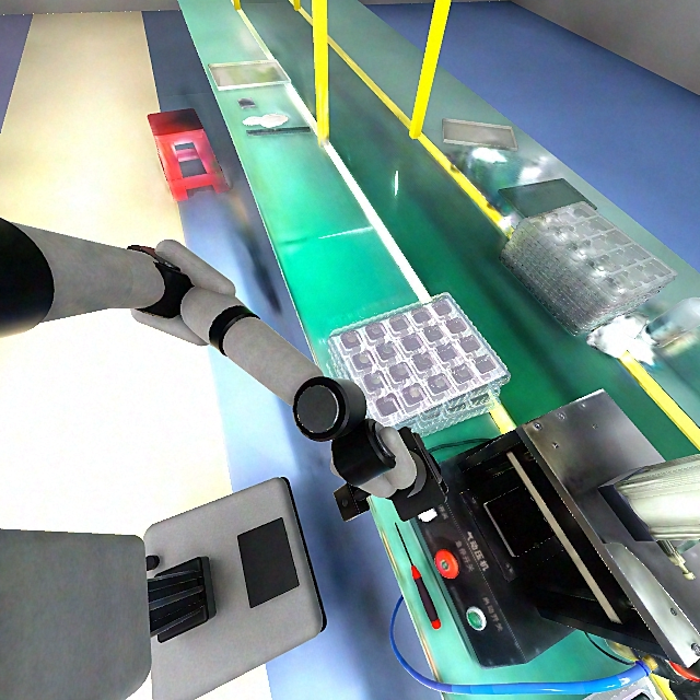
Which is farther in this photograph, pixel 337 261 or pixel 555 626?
pixel 337 261

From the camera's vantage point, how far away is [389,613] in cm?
110.9

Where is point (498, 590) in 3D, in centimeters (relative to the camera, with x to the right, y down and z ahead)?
(22.3, 36.2, 48.0)

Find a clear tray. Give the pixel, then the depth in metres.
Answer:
(407, 364), 0.668 metres

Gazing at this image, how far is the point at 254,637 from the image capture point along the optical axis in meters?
0.905

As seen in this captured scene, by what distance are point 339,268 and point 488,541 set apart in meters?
0.732

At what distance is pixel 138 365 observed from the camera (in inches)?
60.46

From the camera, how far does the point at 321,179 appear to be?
115.3 centimetres

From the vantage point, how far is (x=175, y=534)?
1020mm

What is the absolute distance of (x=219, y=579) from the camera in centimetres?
96.8

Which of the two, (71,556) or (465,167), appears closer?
(71,556)

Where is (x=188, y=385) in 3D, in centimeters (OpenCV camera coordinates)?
(-75.9, 16.7, 149.9)

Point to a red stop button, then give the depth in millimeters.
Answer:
(446, 557), 509 millimeters

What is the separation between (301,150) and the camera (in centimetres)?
124.8

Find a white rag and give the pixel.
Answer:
(621, 326)

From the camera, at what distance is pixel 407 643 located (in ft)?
3.510

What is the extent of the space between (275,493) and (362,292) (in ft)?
2.459

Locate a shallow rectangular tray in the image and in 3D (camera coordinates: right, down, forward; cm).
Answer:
(459, 135), at (47.7, -93.3, 138.3)

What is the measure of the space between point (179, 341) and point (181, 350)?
0.055 meters

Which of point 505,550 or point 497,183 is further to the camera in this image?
point 497,183

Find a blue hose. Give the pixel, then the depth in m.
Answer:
(499,688), 0.402 m

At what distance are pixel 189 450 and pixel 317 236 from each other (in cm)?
103.1
